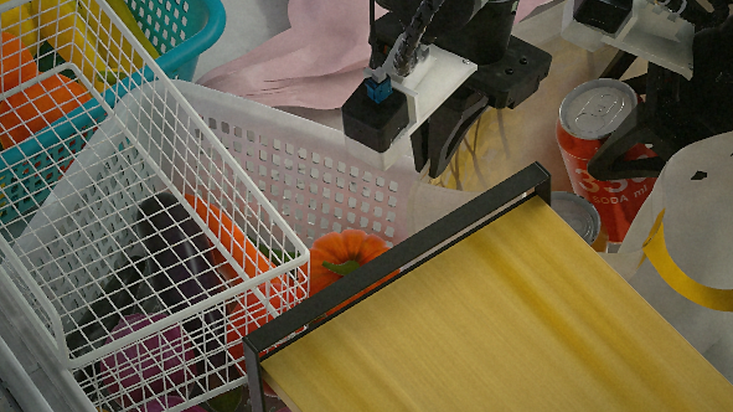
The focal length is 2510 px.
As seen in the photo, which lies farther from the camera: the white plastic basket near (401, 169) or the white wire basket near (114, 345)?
The farther one is the white plastic basket.
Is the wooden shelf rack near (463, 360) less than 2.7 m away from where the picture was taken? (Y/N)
Y
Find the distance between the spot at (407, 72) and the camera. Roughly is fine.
The spot at (407, 72) sits about 1.5 m away.
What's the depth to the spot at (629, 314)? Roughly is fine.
Roughly 1.4 m.
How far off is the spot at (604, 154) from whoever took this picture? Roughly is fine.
Somewhere near 1.7 m.
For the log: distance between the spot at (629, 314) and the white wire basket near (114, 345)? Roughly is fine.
About 0.3 m, straight-line.
